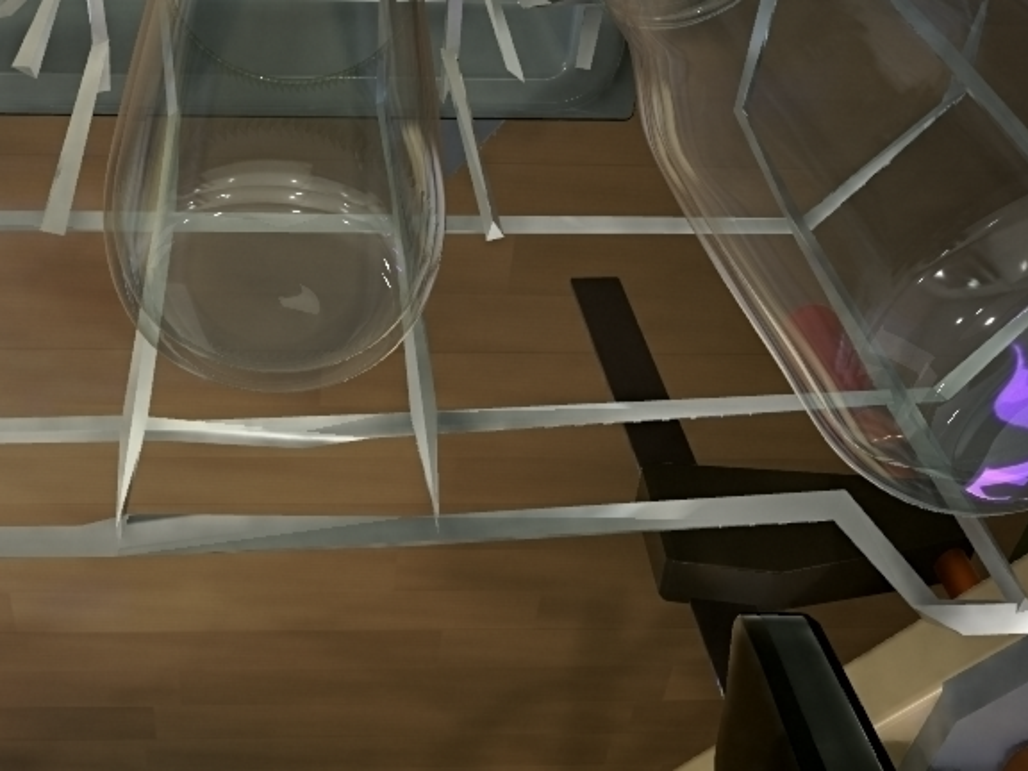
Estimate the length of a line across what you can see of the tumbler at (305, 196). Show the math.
Physical span ~ 6.7 cm
Edges: (103, 196), (446, 196)
Apparent span = 446 - 103 = 343 px
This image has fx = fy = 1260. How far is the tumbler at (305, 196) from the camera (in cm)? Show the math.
Distance = focal length * physical span / apparent span = 1260 * 6.7 / 343 = 24.6 cm
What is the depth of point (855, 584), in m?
0.346
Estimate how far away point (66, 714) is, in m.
1.442
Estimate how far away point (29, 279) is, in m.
1.066
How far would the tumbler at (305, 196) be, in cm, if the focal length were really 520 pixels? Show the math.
Distance = focal length * physical span / apparent span = 520 * 6.7 / 343 = 10.2 cm
